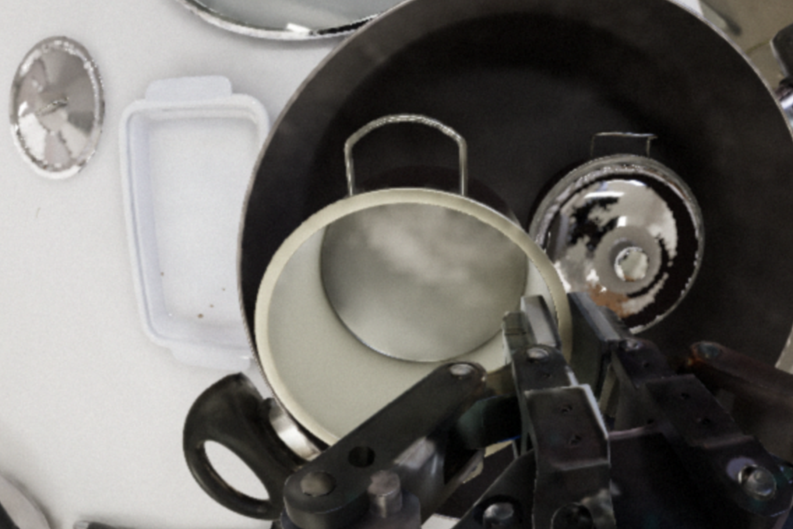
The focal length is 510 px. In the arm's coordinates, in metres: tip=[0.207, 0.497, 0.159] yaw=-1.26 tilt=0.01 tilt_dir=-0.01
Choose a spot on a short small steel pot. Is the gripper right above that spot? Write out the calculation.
Short small steel pot: at (592, 162)
Going straight down, the gripper lands at: (509, 225)
Offset right in the image ≈ 0.038 m
Offset up in the image ≈ 0.040 m
Image right, in the arm's axes = (cos(yaw), sin(yaw)) = (cos(-1.26), sin(-1.26)) = (0.306, -0.952)
Image up, in the arm's axes = (-sin(yaw), cos(yaw)) = (0.952, 0.306)
Move = offset right * image right + offset up * image up = 0.038 * (0.306, -0.952) + 0.040 * (0.952, 0.306) = (0.050, -0.024) m
Target = tip + move = (0.207, 0.497) + (0.050, -0.024) = (0.257, 0.473) m
Length of the move = sqrt(0.050^2 + (-0.024)^2) = 0.055 m
Lined up (within 0.02 m)? 0.055 >= 0.02, so no
